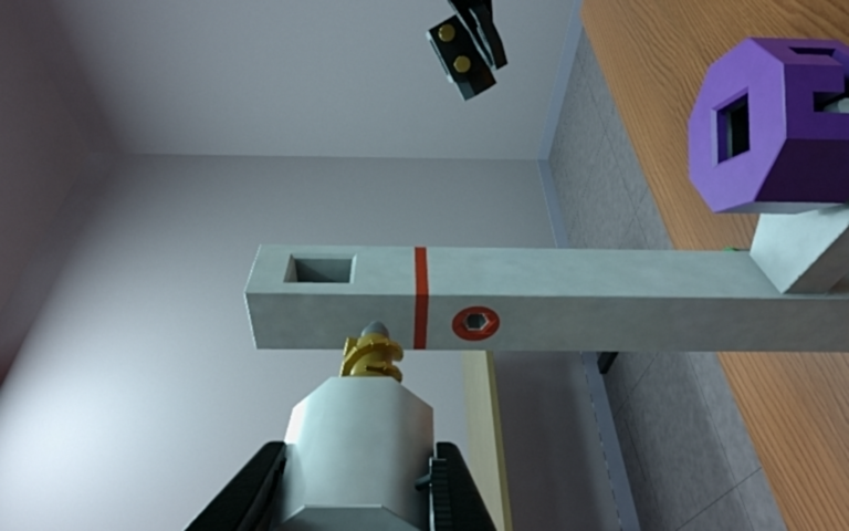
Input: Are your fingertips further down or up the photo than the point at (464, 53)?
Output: down
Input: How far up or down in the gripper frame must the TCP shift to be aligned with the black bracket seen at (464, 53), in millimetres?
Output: up: 6
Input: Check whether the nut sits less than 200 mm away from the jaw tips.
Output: yes
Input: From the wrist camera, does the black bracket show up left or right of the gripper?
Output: right
